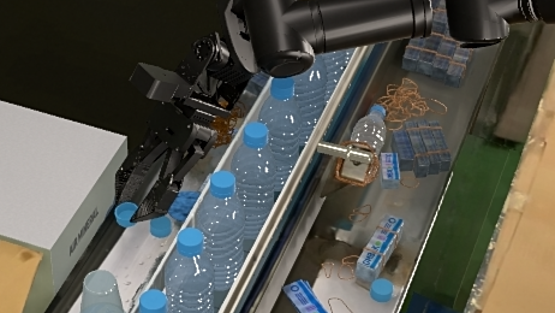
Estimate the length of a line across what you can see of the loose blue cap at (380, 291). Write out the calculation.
True size ≈ 3.4 cm
Opposite edges: (379, 301), (383, 279)
Size in the image = sqrt((383 - 379)^2 + (301 - 279)^2) = 22 px
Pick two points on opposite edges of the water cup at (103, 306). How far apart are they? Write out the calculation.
True size ≈ 6.4 cm
Opposite edges: (80, 302), (124, 310)
Size in the image = sqrt((124 - 80)^2 + (310 - 302)^2) = 45 px
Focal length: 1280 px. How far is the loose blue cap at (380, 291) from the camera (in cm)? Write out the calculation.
Distance = focal length * true size / size in the image = 1280 * 3.4 / 22 = 197.8 cm
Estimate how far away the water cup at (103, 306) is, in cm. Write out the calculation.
Distance = focal length * true size / size in the image = 1280 * 6.4 / 45 = 182.0 cm
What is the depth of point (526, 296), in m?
2.037
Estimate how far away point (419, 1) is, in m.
1.649
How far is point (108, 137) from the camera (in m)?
1.913
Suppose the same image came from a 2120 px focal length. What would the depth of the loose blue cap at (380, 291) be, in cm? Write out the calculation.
Distance = focal length * true size / size in the image = 2120 * 3.4 / 22 = 327.6 cm
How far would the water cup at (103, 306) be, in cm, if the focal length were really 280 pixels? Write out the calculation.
Distance = focal length * true size / size in the image = 280 * 6.4 / 45 = 39.8 cm
